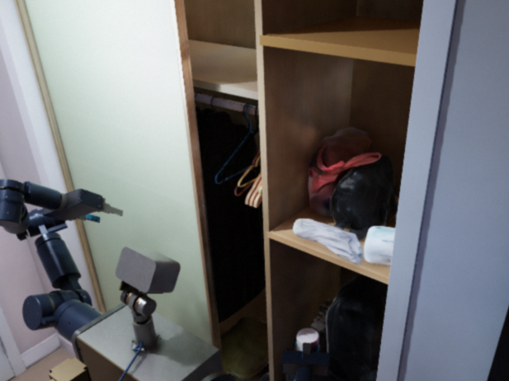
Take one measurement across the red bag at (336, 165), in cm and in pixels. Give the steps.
Physical size ≈ 28.5 cm
Edge pixels: (309, 198), (365, 132)
Apparent size = √((365 - 309)² + (198 - 132)²) = 87 px
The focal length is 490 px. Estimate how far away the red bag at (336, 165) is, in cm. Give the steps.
Depth = focal length · physical size / apparent size = 490 · 28.5 / 87 = 160.5 cm
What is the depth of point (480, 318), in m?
1.066
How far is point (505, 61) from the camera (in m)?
0.820
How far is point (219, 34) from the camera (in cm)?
187.3
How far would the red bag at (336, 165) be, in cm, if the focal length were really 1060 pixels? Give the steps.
Depth = focal length · physical size / apparent size = 1060 · 28.5 / 87 = 347.2 cm
